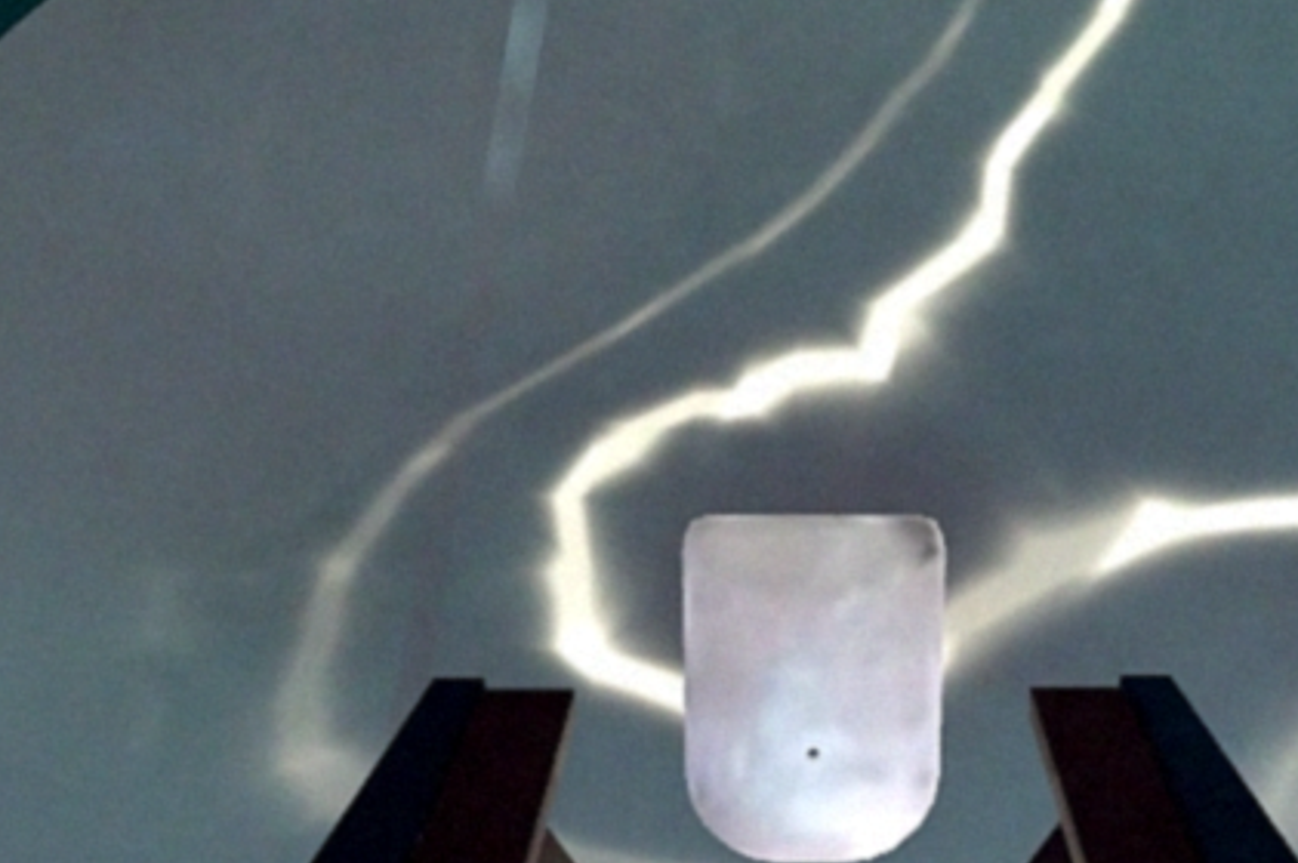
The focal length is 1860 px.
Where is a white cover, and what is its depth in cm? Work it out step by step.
Location: (855, 679)
Opposite edges: (685, 688), (939, 688)
Span in the image = 939 − 685 = 254 px
Physical span ≈ 2.2 cm
Depth = focal length × physical span / span in the image = 1860 × 2.2 / 254 = 16.1 cm
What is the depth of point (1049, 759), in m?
0.142
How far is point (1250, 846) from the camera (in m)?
0.125
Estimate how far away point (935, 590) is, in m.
0.158
